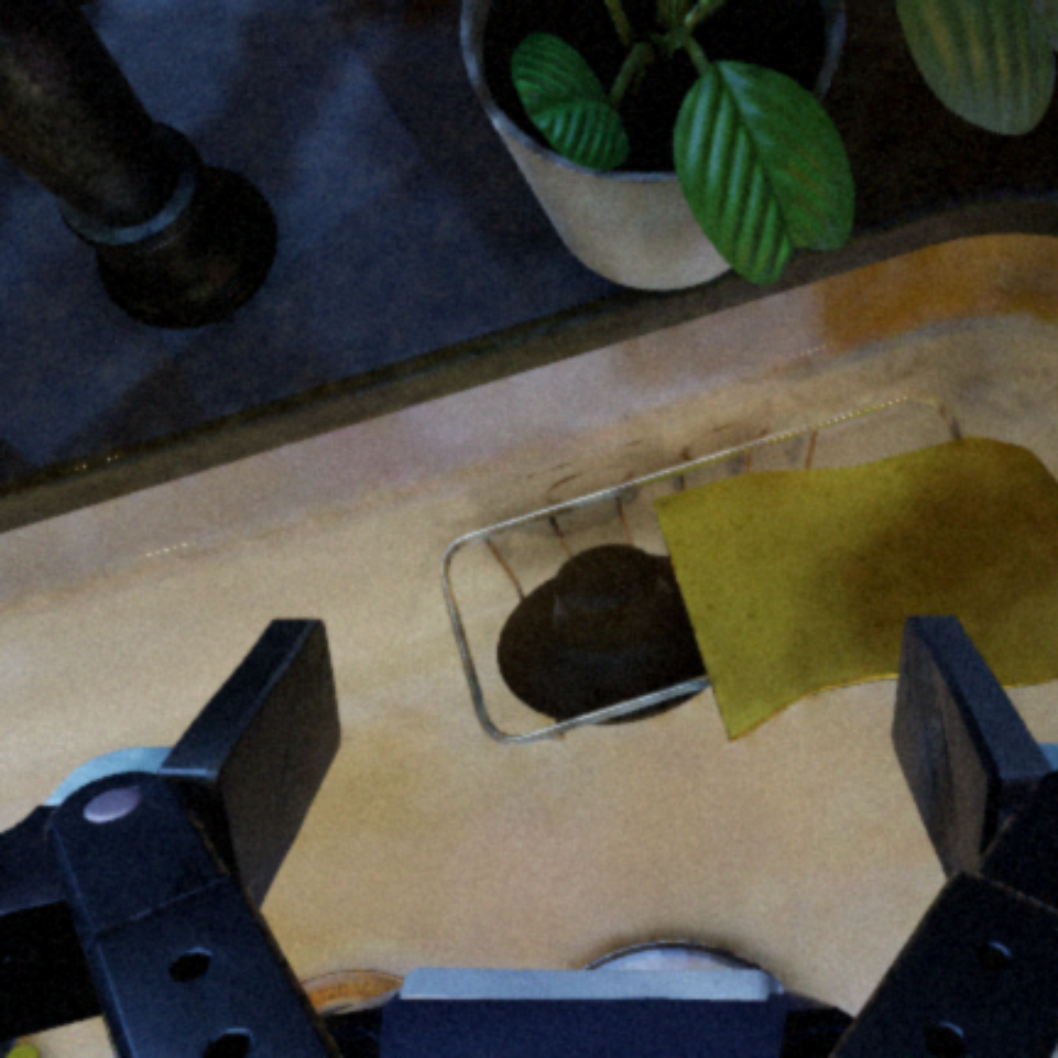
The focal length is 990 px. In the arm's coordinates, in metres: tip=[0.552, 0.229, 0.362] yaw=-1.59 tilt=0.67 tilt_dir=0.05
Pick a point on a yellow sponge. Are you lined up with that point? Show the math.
Yellow sponge: at (983, 532)
Going straight down, the gripper lands at: (670, 740)
Gap right in the picture ≈ 0.097 m
Gap up in the picture ≈ 0.052 m
Picture right, in the arm's axes = (cos(yaw), sin(yaw)) = (cos(-1.59), sin(-1.59)) = (-0.019, -1.000)
Picture up, in the arm's axes = (-sin(yaw), cos(yaw)) = (1.000, -0.019)
Move = gap right × picture right + gap up × picture up = 0.097 × (-0.019, -1.000) + 0.052 × (1.000, -0.019) = (0.050, -0.098) m
Target = tip + move = (0.552, 0.229) + (0.050, -0.098) = (0.602, 0.131) m
Distance to move = √(0.050² + (-0.098)²) = 0.110 m
Lined up (within 0.02 m)? 0.110 ≥ 0.02, so no
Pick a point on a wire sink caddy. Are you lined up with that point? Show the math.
Wire sink caddy: at (816, 427)
Going straight down, the gripper lands at: (670, 740)
Gap right in the picture ≈ 0.051 m
Gap up in the picture ≈ 0.091 m
Picture right, in the arm's axes = (cos(yaw), sin(yaw)) = (cos(-1.59), sin(-1.59)) = (-0.019, -1.000)
Picture up, in the arm's axes = (-sin(yaw), cos(yaw)) = (1.000, -0.019)
Move = gap right × picture right + gap up × picture up = 0.051 × (-0.019, -1.000) + 0.091 × (1.000, -0.019) = (0.090, -0.053) m
Target = tip + move = (0.552, 0.229) + (0.090, -0.053) = (0.642, 0.176) m
Distance to move = √(0.090² + (-0.053)²) = 0.104 m
Lined up (within 0.02 m)? 0.104 ≥ 0.02, so no
